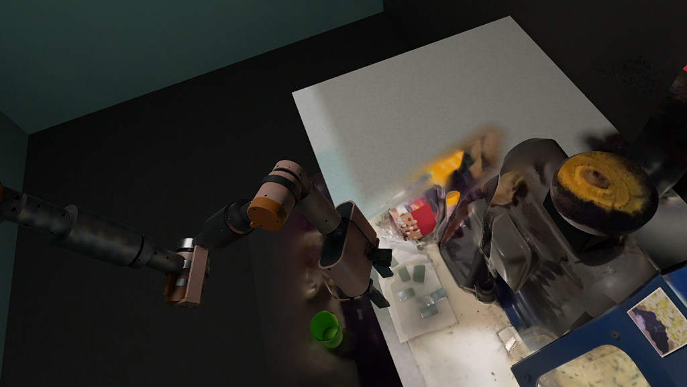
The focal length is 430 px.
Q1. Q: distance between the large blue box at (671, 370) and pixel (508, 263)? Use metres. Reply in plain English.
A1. It comes to 0.292 meters.

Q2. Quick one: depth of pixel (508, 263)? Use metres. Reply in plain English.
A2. It's 0.725 meters away.

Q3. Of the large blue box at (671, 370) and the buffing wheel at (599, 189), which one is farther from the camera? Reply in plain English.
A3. It's the buffing wheel.

